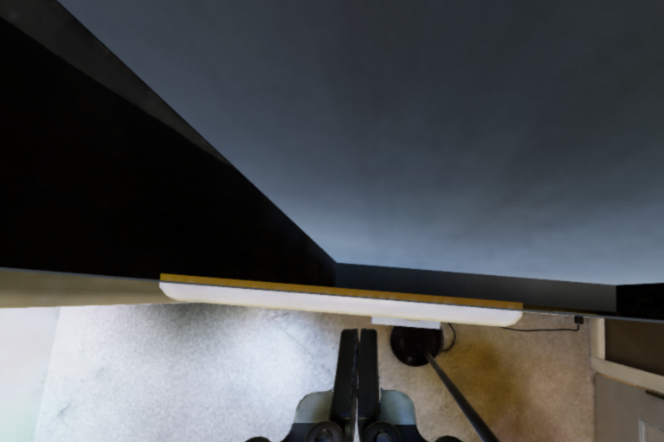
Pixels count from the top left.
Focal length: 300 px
Query: What is the fingertip distance to pixel (516, 128), in inches?
Result: 8.3 inches.
Query: From the tips of the fingers, how far is it to pixel (41, 151), in inches?
Result: 7.5 inches.
